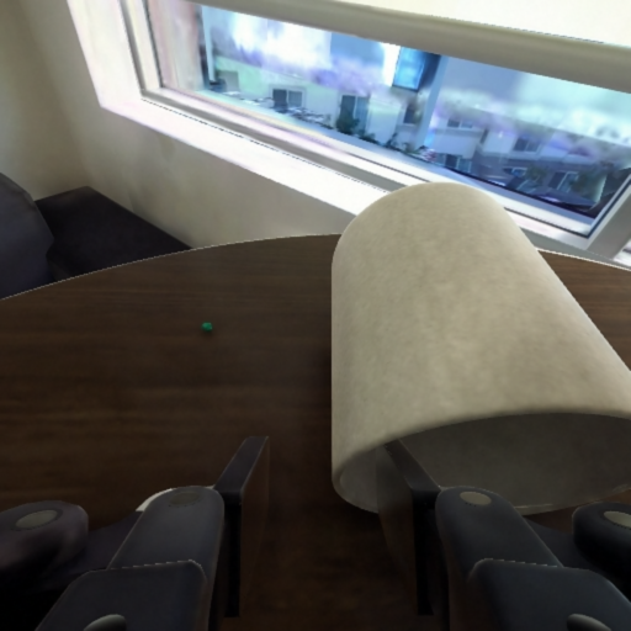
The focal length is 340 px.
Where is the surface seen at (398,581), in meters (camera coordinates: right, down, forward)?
(0.026, 0.083, 0.105)

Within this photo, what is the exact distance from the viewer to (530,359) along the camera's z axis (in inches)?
2.66

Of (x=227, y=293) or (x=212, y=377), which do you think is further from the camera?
(x=227, y=293)

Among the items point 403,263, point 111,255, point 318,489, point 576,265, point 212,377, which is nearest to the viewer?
point 403,263

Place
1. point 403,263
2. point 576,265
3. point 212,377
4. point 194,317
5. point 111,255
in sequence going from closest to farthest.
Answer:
point 403,263 → point 212,377 → point 194,317 → point 576,265 → point 111,255

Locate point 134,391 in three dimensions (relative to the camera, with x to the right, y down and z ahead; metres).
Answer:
(-0.075, 0.032, 0.141)

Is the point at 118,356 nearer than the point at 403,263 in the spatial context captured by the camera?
No

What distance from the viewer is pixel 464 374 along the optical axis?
6.8 cm

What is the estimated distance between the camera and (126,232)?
99.5 cm

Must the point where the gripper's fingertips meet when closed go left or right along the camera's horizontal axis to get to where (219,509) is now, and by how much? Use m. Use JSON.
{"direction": "left", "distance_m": 0.017}

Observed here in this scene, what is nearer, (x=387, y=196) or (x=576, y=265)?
(x=387, y=196)

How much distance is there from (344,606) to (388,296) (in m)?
0.092

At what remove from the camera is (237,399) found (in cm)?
14.2

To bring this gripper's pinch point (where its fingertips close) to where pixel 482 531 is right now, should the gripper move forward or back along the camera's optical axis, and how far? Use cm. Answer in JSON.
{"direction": "back", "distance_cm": 5.3}

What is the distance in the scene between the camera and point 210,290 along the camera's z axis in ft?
0.613

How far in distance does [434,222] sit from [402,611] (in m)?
0.118

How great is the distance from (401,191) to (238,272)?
0.109 metres

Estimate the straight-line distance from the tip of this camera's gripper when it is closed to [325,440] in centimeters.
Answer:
3.7

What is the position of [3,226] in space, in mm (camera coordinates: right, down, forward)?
(-748, -214, 807)

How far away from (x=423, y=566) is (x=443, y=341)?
0.042 meters

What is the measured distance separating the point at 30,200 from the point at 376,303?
1081mm

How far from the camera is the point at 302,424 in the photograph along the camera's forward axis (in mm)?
138

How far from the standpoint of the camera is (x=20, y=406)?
0.132 m

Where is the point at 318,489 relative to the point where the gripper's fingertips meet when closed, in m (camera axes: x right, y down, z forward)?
(-0.001, 0.017, 0.024)

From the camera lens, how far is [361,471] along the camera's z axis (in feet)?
0.372

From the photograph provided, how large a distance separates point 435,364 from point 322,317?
0.364ft

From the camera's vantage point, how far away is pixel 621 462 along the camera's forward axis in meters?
0.092
